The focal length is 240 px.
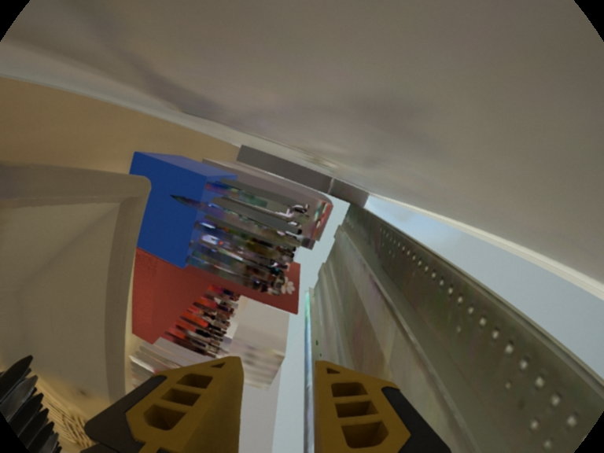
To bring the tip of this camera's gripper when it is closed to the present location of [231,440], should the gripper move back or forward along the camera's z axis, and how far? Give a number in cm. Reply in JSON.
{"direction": "back", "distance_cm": 3.2}

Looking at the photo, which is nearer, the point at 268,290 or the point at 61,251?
the point at 61,251

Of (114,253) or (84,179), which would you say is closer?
(84,179)

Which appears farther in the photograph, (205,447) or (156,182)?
(156,182)

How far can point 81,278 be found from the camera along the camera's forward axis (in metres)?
0.10

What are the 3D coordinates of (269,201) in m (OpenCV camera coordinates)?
(-0.027, -0.020, 0.199)

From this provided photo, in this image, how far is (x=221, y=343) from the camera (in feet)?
1.28

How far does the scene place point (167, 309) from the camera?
0.860 ft

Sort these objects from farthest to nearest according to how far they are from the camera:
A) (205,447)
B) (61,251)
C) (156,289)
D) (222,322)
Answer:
(222,322) → (156,289) → (61,251) → (205,447)

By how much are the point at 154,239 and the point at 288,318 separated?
0.39 m

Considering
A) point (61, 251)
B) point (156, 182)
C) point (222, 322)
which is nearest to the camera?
point (61, 251)

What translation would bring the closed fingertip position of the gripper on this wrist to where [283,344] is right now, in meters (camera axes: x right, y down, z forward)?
(-0.025, 0.163, 0.336)

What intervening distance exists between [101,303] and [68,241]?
0.135ft

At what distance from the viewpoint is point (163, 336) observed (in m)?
0.29

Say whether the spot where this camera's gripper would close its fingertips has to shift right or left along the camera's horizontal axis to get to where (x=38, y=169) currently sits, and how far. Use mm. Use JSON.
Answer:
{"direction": "left", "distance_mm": 66}

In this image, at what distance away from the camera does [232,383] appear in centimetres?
7.5

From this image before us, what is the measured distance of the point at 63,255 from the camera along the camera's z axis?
0.09 metres

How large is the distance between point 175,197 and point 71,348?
0.15 metres

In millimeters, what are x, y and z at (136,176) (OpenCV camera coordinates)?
(-79, -24, 96)

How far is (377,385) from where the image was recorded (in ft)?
0.21

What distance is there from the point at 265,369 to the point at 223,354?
0.09m

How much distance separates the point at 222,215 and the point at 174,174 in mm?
58

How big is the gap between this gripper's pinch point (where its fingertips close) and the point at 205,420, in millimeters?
50

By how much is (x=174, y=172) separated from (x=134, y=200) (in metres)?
0.10

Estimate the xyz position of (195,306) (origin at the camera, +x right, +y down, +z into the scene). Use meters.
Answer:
(-0.140, 0.105, 0.288)

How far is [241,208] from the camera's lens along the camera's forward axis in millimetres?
228

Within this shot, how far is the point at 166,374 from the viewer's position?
2.50 inches
